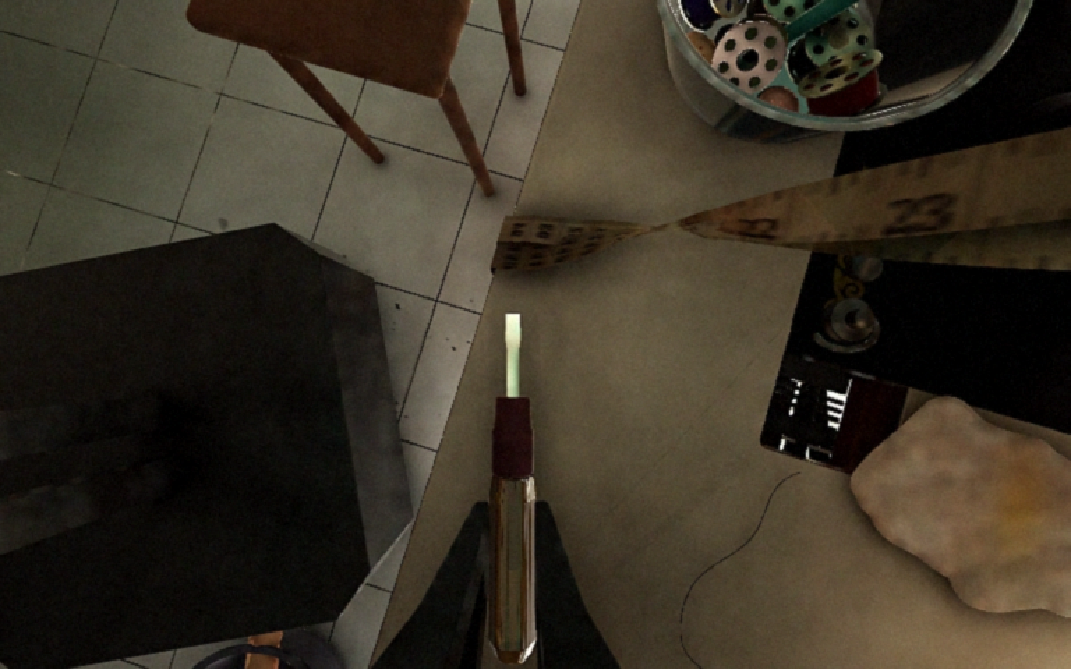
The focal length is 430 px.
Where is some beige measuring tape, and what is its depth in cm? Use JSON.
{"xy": [972, 188], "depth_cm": 6.2}
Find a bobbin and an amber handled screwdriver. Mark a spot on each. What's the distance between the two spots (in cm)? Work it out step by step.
Bobbin: pixel (731, 63), depth ≈ 13.5 cm
Amber handled screwdriver: pixel (509, 513), depth ≈ 10.5 cm
Offset in the image plane ≈ 14.7 cm
Depth offset = 13.5 − 10.5 = 3.0 cm
Straight-line distance = √(offset in the image plane² + depth offset²) = √(14.7² + 3.0²) = 15.0 cm
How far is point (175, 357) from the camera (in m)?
0.649
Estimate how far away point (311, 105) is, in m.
0.930
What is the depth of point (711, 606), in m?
0.141
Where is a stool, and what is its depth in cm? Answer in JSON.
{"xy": [427, 52], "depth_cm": 45.9}
